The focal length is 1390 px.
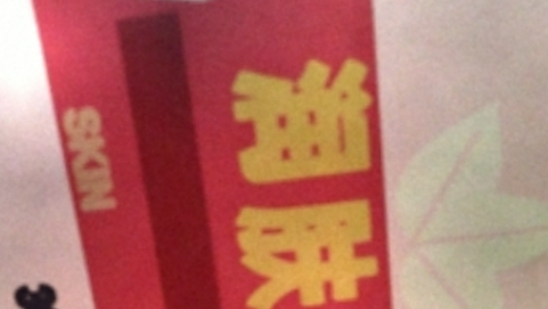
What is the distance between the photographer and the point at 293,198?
9.5 cm

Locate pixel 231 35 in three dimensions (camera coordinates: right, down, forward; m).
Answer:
(-0.003, -0.008, 0.089)

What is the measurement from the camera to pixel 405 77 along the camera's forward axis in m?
0.09

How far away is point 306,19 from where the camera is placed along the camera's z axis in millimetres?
88

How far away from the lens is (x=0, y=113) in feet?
0.29

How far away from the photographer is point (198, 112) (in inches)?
3.59

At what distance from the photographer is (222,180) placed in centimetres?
9.4

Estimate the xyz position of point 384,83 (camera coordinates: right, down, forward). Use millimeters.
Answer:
(7, -5, 91)

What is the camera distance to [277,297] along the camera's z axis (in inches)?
3.91

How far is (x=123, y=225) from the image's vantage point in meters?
0.10

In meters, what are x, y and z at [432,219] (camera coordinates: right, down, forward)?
(0.011, 0.004, 0.097)

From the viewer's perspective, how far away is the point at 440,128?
93mm
